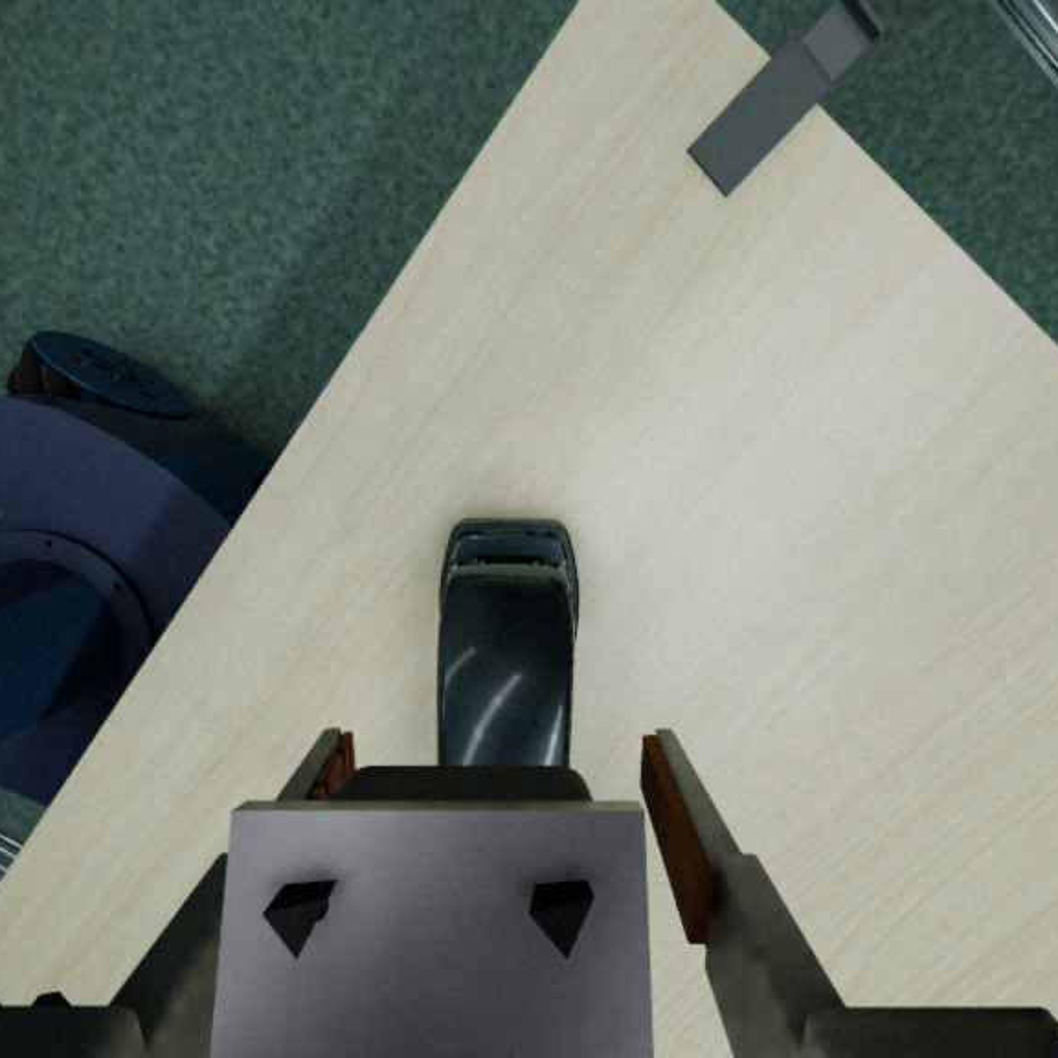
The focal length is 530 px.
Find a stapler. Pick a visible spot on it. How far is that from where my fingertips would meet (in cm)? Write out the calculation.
Where the fingertips would meet: at (498, 760), depth ≈ 12.5 cm
Stapler: at (495, 583), depth ≈ 16.9 cm
Forward = object depth - fingertip depth = 16.9 - 12.5 = 4.4 cm
Right of the fingertips ≈ -0.3 cm
Down from the fingertips ≈ -3.7 cm
Distance = √(forward² + right² + down²) = √(4.4² + (-0.3)² + (-3.7)²) = 5.8 cm
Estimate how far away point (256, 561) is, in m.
0.210
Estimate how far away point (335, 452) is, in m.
0.199
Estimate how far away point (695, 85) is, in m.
0.170
